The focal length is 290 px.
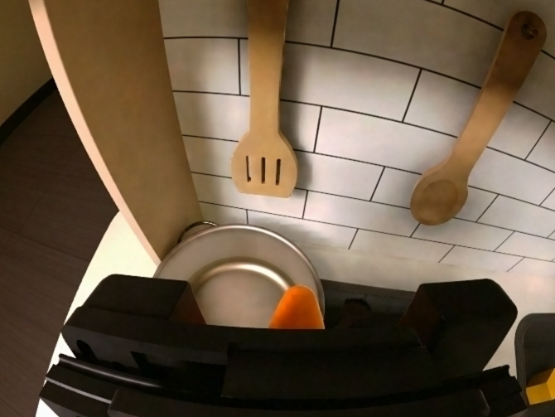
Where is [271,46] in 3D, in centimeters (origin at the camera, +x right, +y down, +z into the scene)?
(-0.3, -7.3, 11.8)

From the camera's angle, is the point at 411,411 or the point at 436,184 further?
the point at 436,184

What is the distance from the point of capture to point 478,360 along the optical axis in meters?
0.045

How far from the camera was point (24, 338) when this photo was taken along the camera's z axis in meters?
0.641

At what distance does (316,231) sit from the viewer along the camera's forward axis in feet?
0.850

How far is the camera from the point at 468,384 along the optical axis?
34 mm

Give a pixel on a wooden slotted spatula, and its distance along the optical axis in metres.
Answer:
(260, 132), 0.157 metres

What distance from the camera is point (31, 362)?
598 mm

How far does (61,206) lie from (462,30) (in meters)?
1.318

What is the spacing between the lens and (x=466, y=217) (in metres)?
0.205

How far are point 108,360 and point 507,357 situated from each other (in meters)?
0.322

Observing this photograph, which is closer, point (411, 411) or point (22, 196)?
point (411, 411)

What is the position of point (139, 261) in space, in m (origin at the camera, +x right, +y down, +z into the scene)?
(-0.133, 0.050, 0.256)

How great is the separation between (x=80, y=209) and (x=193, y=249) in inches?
40.82

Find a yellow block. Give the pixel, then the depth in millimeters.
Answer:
[543,381], 190 millimeters

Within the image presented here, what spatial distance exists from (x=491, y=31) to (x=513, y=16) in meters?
0.026

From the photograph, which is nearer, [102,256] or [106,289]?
[106,289]

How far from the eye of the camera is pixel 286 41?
0.134 m

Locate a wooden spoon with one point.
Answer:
(429, 202)

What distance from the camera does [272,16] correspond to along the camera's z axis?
0.107 m
